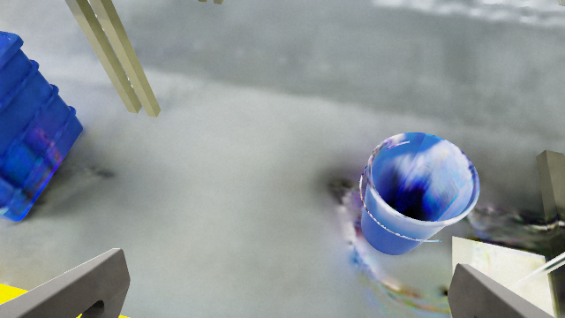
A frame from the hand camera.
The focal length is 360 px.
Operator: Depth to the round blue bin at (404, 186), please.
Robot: 106.9 centimeters
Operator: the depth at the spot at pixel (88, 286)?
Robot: 9.0 centimeters
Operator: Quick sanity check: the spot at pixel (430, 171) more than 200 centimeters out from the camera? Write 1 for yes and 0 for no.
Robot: 0
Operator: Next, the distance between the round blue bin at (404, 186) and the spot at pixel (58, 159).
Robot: 114.6 centimeters
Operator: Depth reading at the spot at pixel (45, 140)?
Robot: 115.4 centimeters
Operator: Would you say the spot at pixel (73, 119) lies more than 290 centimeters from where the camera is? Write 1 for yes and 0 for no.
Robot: 0
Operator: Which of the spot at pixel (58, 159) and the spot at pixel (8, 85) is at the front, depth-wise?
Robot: The spot at pixel (8, 85)
